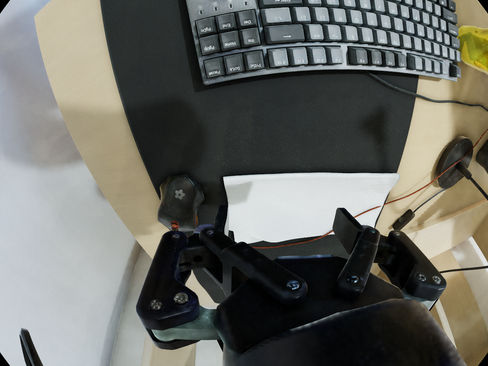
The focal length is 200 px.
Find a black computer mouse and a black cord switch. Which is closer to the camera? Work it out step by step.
Black computer mouse: pixel (178, 205), depth ≈ 27.0 cm
Black cord switch: pixel (409, 217), depth ≈ 33.5 cm
Compare the depths: 27.0 < 33.5
Closer to the camera: black computer mouse
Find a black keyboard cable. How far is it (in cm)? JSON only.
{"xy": [415, 95], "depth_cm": 19.8}
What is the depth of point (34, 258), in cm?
31.2
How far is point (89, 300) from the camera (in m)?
0.464
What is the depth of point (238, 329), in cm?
5.5
